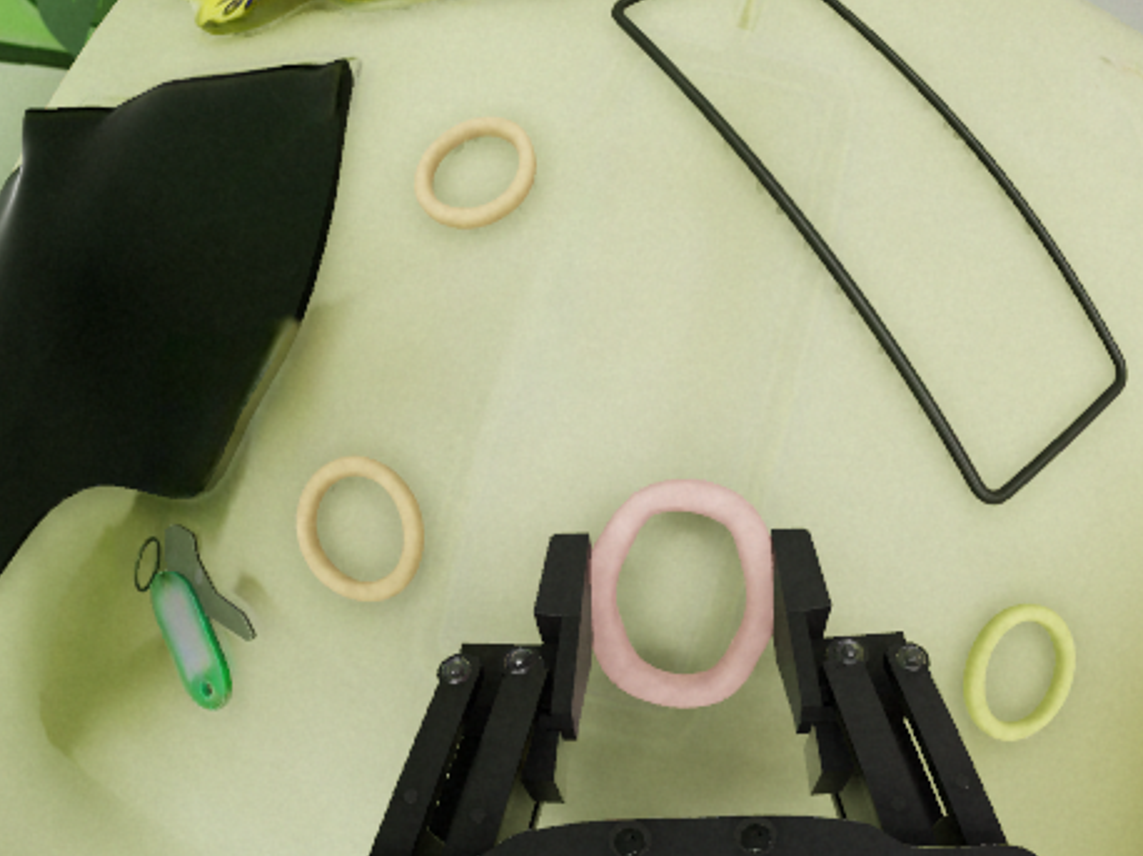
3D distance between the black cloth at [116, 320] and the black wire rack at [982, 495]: 11 inches.
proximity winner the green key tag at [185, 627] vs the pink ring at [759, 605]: The pink ring.
